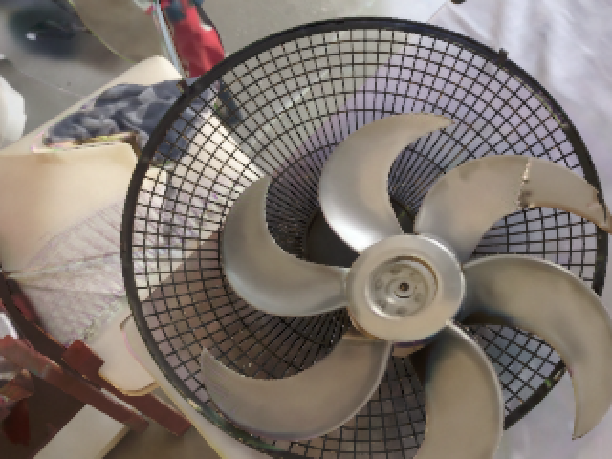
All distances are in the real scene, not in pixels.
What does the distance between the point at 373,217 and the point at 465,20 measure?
276 mm

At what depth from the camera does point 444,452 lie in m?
0.649

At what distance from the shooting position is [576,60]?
2.819 ft

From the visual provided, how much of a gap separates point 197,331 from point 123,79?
71.4cm

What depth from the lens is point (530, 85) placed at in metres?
0.779

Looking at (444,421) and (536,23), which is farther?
(536,23)

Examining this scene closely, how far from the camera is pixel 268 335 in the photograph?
0.786 m

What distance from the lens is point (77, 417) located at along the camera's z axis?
1.580 metres

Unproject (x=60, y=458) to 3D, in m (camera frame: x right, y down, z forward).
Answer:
(-0.455, 0.424, 1.552)

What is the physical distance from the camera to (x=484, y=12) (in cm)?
90.1

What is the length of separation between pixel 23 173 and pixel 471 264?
84.6 cm

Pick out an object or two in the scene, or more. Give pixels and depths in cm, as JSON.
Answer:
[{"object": "silver fan blades", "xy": [383, 303], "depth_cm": 71.8}, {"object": "cream chair seat", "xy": [27, 190], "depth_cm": 130.0}]

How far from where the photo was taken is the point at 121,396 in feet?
4.185

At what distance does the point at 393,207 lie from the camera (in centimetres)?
80.9

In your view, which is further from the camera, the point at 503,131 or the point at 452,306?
the point at 503,131

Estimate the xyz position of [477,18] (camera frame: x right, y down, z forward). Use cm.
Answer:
(18.5, -22.8, 89.9)

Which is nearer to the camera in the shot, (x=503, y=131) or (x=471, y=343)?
(x=471, y=343)

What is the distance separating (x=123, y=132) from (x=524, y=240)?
2.361ft
